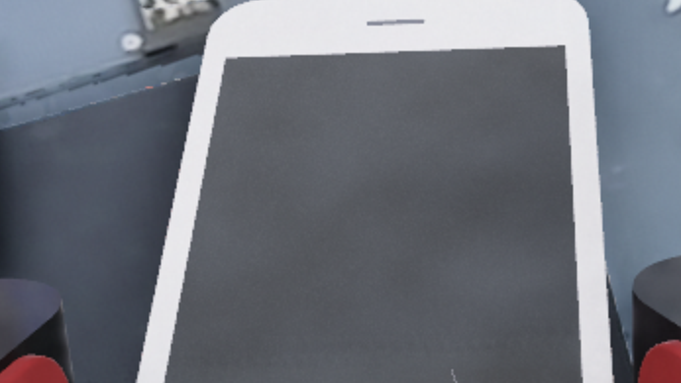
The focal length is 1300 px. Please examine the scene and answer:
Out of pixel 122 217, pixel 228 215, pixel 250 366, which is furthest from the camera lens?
pixel 122 217

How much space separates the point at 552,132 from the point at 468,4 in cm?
4.0

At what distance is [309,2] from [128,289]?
0.241ft

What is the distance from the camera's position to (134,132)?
0.943ft

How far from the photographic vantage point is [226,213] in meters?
0.238

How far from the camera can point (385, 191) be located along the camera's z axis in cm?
23.7

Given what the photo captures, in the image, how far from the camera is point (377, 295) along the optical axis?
8.72 inches

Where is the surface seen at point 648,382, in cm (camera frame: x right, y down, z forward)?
(4.1, 2.5, 17.0)

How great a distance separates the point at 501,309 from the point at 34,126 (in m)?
0.125

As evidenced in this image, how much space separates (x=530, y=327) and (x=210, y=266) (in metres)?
0.058

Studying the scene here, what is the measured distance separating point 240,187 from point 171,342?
35 millimetres

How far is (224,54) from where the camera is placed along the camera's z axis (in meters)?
0.267

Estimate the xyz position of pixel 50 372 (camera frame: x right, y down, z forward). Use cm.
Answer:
(-3.9, 2.4, 17.8)

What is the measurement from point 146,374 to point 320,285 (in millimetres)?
33

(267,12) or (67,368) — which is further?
(267,12)

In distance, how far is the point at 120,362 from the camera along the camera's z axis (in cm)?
28.6

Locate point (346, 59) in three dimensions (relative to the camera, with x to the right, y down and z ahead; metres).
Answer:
(0.001, -0.026, 0.261)

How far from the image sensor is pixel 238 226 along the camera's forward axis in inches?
9.28

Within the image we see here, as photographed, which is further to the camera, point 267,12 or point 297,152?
point 267,12

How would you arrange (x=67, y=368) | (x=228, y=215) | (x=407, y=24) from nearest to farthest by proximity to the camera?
1. (x=67, y=368)
2. (x=228, y=215)
3. (x=407, y=24)

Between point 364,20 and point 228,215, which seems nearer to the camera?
point 228,215

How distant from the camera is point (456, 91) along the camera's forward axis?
0.251 meters

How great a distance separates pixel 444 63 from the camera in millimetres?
256
